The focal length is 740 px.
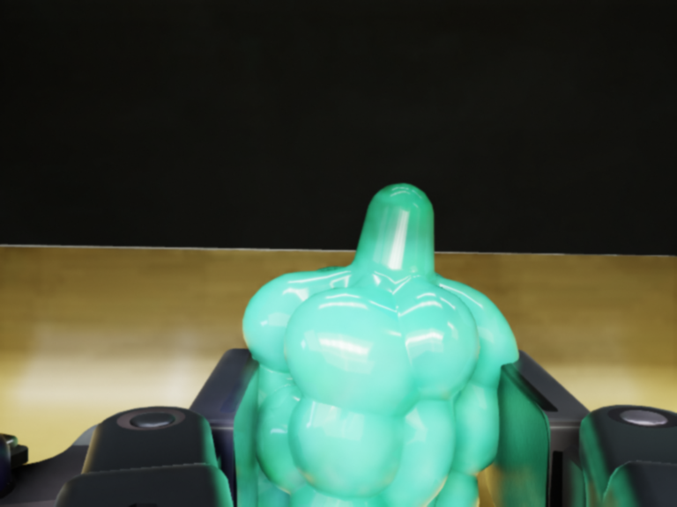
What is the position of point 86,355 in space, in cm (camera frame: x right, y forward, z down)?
(-6.4, 19.0, 2.6)

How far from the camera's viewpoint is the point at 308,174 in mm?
201

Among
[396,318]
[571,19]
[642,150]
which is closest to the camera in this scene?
[396,318]

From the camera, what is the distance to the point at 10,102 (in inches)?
7.47

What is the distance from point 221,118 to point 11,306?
78 millimetres

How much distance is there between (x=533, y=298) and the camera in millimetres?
202

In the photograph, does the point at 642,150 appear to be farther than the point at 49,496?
Yes

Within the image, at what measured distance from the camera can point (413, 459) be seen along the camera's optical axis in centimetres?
9.8

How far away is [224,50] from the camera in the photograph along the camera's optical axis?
0.583 ft

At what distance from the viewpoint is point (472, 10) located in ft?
0.553

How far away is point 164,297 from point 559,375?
0.348 feet

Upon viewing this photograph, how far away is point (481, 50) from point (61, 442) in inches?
5.25

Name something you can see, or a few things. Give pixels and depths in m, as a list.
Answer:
- green bumpy toy [342,353]: 0.094 m

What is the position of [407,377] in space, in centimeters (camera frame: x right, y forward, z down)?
(0.9, 9.6, 1.6)

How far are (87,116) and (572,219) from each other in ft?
0.438

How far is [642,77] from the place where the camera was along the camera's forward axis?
178 millimetres

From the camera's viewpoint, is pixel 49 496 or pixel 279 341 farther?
pixel 279 341

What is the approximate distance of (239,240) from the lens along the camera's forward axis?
218mm
